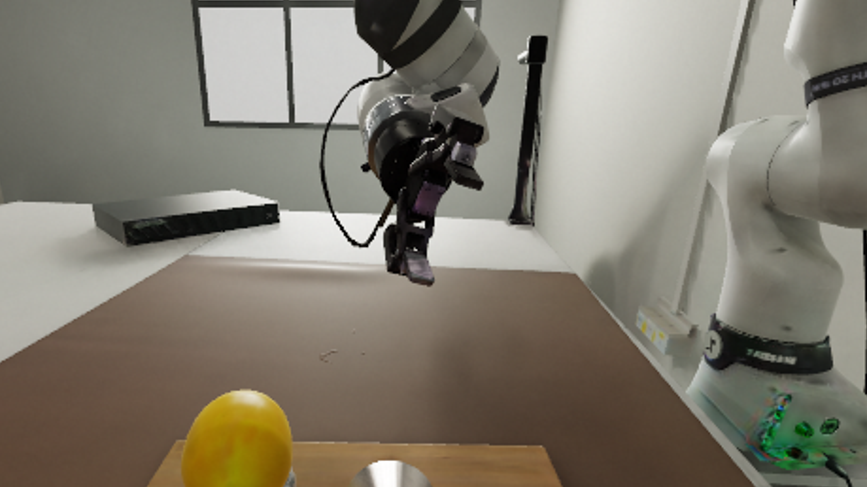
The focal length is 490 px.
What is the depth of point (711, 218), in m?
1.530
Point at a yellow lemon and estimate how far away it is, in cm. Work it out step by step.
Position in the image: (257, 452)
Edge pixels: (183, 453), (292, 453)
Apparent size = 292 - 183 = 109 px
Actual size ~ 6.0 cm
Distance = focal length * actual size / apparent size = 490 * 6.0 / 109 = 27.0 cm
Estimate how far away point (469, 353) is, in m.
0.629
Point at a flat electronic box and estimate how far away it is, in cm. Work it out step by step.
Position in the image: (153, 227)
Edge pixels: (98, 226), (279, 208)
Apparent size = sqrt((279 - 98)**2 + (226 - 208)**2) = 182 px
Actual size ~ 43.3 cm
Distance = focal length * actual size / apparent size = 490 * 43.3 / 182 = 116.6 cm
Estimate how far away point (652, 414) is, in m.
0.510
